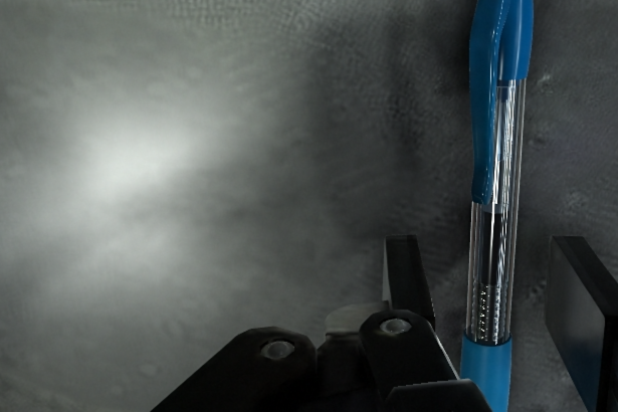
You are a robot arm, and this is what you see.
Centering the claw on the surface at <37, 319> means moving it 9.9 centimeters to the left and 1.1 centimeters down.
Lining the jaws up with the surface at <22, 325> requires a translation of 10.3 centimeters to the left and 1.3 centimeters down.
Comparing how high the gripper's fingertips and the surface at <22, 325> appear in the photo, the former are higher.
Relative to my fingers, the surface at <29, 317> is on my left.
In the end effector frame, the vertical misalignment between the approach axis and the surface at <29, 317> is 1.1 centimeters down.
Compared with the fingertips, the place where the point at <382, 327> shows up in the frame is lower.
